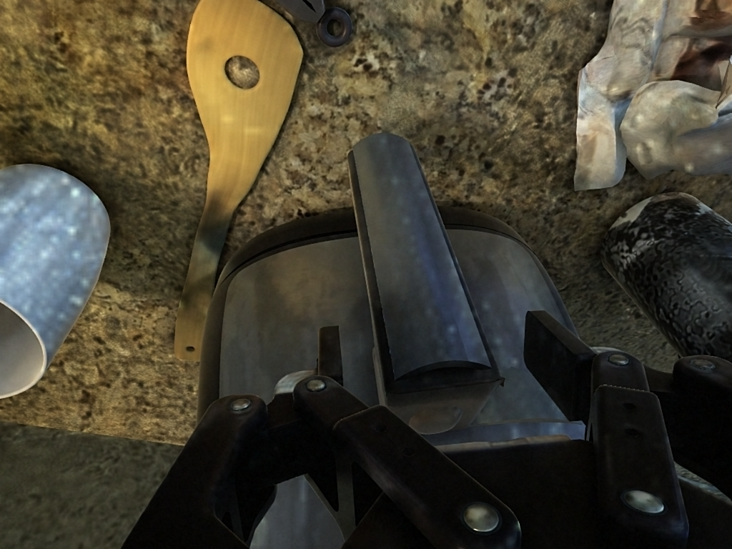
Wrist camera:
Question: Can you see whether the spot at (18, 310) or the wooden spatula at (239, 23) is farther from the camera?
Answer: the wooden spatula at (239, 23)

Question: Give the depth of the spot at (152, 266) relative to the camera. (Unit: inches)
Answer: approx. 13.9 in

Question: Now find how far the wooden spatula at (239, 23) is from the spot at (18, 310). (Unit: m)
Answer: approx. 0.187 m

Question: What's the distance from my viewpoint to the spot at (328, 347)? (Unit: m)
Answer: approx. 0.142 m

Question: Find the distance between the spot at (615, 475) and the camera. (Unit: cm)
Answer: approx. 7.7 cm

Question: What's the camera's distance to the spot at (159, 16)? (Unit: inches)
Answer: approx. 10.0 in

